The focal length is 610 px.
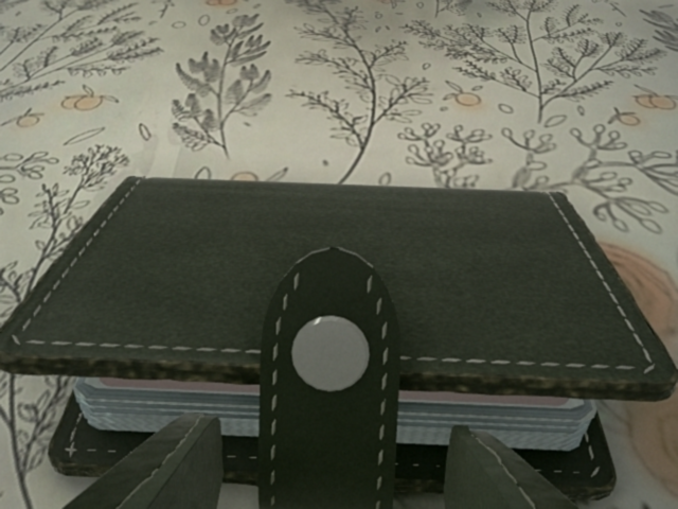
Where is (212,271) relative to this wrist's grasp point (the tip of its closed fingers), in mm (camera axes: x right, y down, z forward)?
(-22, -27, 15)

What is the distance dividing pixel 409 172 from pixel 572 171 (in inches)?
1.99

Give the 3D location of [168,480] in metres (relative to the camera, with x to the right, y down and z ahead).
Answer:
(-0.019, 0.026, 0.070)

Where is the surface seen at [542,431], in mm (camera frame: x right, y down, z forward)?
(37, 32, 111)

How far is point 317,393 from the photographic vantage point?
0.09 m

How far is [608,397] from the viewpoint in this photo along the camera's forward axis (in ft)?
0.30

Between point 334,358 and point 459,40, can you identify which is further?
point 459,40

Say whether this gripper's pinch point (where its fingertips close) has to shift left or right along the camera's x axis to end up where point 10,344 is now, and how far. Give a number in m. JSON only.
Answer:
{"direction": "left", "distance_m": 0.050}

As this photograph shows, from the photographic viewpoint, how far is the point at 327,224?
0.426 feet

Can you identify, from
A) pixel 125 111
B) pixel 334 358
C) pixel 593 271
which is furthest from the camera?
pixel 125 111

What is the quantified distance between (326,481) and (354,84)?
0.551 feet

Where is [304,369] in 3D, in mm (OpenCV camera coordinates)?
(-5, 16, 87)

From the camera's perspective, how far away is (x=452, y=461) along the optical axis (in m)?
0.09

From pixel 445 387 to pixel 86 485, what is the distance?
70 mm

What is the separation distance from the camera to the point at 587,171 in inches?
7.46

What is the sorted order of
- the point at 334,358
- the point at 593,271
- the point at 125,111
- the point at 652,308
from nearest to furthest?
the point at 334,358, the point at 593,271, the point at 652,308, the point at 125,111

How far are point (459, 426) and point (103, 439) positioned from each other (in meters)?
0.07

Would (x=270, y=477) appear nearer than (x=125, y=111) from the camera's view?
Yes

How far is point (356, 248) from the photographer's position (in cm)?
12.1

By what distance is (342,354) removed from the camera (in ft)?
0.28

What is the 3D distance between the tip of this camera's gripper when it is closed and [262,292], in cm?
2.9

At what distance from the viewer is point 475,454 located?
0.08 meters

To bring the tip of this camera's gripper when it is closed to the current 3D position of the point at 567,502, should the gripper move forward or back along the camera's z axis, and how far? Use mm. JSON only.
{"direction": "back", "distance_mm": 28}

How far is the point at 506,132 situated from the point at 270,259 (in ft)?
0.39

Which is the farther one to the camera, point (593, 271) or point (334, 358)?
point (593, 271)

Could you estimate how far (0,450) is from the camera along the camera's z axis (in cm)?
11.9

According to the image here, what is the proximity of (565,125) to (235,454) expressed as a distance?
15.7 centimetres
